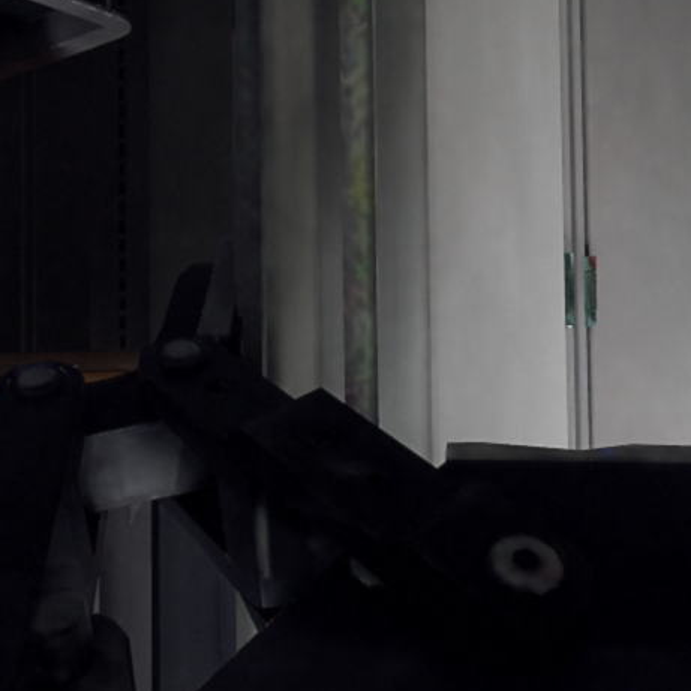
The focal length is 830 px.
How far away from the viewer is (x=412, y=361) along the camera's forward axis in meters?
0.140

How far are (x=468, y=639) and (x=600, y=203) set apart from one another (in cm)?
78.5

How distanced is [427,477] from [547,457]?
2.1 centimetres

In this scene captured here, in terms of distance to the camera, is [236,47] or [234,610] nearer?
[236,47]

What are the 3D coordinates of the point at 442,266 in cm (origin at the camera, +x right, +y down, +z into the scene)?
(1.8, -1.5, 15.2)

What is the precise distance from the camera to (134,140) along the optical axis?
41.63 inches

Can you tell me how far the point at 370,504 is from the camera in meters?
0.082

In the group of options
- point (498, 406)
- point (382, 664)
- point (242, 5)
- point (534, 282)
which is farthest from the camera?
point (534, 282)

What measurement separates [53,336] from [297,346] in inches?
38.94

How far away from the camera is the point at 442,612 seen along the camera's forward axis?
7.4 cm

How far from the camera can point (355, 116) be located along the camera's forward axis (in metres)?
0.118

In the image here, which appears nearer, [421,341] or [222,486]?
[222,486]

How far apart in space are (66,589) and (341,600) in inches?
1.04

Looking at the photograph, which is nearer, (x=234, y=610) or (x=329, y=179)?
(x=329, y=179)

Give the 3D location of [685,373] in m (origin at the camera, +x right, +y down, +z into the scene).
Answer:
(0.421, 0.035, 1.055)

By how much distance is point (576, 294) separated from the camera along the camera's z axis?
757 mm

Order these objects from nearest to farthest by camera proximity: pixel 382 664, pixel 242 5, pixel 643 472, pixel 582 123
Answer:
pixel 382 664 < pixel 643 472 < pixel 242 5 < pixel 582 123

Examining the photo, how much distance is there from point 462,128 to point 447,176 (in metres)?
0.025

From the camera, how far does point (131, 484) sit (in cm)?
11.3

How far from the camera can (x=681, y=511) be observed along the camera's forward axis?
93 mm

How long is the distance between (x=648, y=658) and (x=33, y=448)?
0.224 ft

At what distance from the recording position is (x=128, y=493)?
114 mm

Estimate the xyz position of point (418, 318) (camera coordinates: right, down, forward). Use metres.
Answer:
(0.012, -0.005, 0.139)
